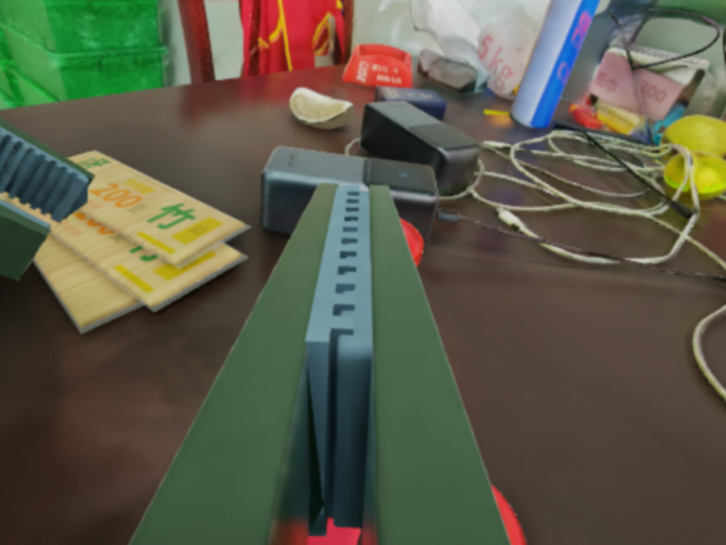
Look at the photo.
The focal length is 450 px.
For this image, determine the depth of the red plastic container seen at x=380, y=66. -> Depth: 665 millimeters.
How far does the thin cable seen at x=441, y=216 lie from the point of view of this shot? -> Its depth is about 332 millimeters.
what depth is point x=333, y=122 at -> Around 502 millimeters.
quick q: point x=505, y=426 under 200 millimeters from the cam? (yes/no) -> No.
